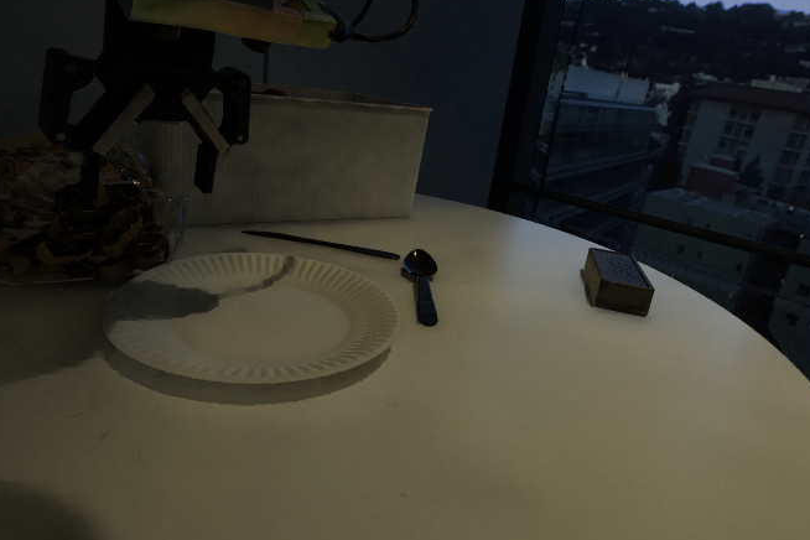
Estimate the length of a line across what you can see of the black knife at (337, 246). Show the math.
Real span: about 18.7 cm
Edges: (246, 230), (399, 257)
Span in the image = sqrt((399 - 246)^2 + (257 - 230)^2) = 155 px
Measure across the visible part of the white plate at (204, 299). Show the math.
Real span: about 21.9 cm
Edges: (102, 318), (401, 318)
Span in the image = 401 - 102 = 299 px
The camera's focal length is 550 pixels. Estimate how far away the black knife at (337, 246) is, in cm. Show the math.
Depth = focal length * real span / span in the image = 550 * 18.7 / 155 = 66.4 cm
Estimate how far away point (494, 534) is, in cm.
25.7
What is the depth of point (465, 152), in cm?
184.1
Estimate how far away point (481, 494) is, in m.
0.281
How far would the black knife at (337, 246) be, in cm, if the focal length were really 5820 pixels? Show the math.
Depth = focal length * real span / span in the image = 5820 * 18.7 / 155 = 702.2 cm
